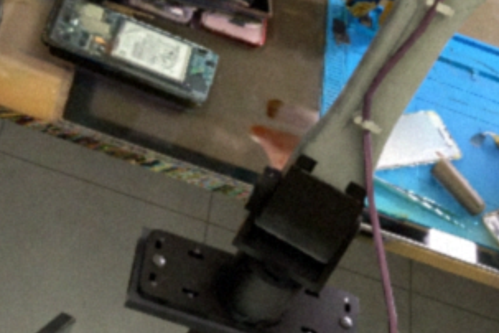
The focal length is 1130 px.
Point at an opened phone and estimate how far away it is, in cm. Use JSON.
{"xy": [177, 75], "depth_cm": 110.7}
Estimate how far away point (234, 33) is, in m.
1.199
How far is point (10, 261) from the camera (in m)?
1.834
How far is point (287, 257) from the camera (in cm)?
92.3
